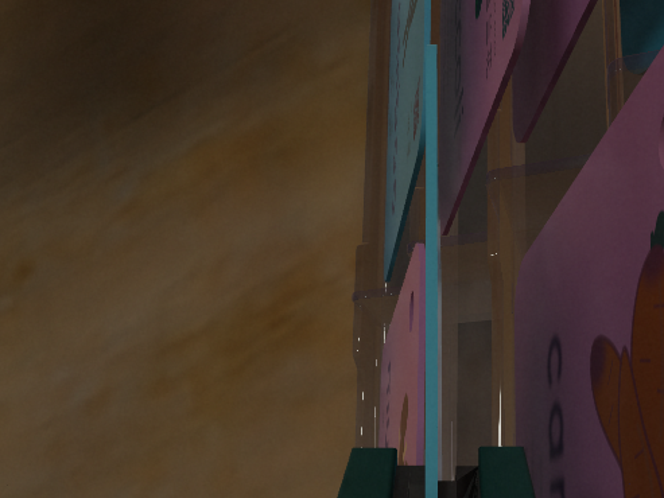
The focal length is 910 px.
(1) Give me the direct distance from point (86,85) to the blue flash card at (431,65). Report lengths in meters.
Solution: 0.231 meters
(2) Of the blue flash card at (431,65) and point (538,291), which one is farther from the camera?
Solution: Point (538,291)
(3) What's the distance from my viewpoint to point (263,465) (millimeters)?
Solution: 225 millimeters
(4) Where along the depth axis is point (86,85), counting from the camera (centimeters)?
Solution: 29.9 centimeters
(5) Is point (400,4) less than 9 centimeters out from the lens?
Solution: Nope
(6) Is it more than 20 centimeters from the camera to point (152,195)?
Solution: Yep
